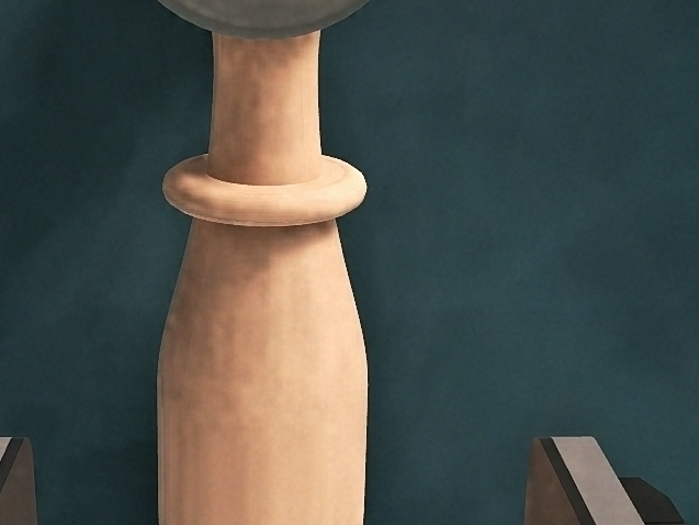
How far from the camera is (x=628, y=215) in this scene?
203mm

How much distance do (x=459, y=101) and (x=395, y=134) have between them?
0.011 metres

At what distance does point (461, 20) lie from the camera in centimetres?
19.9

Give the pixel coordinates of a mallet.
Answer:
(255, 343)

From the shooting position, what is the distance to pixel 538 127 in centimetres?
20.1

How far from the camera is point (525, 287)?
20.2cm

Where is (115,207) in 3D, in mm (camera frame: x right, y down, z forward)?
(-36, -9, 196)

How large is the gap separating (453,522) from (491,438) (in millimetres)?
15

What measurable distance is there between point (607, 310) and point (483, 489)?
3.4 centimetres

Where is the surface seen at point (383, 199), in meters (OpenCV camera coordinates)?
(0.005, -0.010, 0.200)

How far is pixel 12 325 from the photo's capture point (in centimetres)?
19.6

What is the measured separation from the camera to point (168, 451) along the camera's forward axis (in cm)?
17.3

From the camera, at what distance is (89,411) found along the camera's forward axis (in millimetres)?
198

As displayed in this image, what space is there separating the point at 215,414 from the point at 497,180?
6.3cm

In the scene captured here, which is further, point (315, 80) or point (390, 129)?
point (390, 129)

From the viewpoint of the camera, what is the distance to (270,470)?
16.6 cm

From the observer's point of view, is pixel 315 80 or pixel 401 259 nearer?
pixel 315 80
